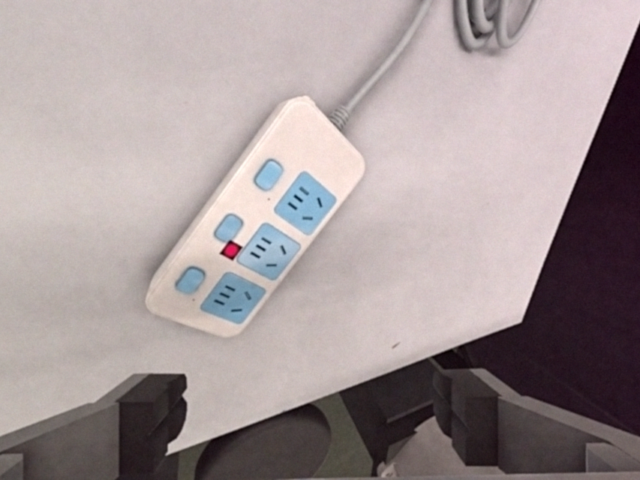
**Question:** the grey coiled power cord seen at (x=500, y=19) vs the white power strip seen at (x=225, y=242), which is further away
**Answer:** That would be the grey coiled power cord.

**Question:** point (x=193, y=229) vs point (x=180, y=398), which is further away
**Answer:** That would be point (x=193, y=229).

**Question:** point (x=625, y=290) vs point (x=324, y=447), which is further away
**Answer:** That would be point (x=625, y=290).

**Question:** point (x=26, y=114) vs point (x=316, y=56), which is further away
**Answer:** That would be point (x=316, y=56).

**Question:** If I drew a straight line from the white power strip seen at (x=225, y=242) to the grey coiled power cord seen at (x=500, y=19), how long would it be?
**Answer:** About 0.258 m, straight-line.

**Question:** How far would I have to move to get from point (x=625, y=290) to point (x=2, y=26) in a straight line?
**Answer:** Close to 1.387 m.

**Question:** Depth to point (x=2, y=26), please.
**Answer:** Somewhere near 0.120 m.

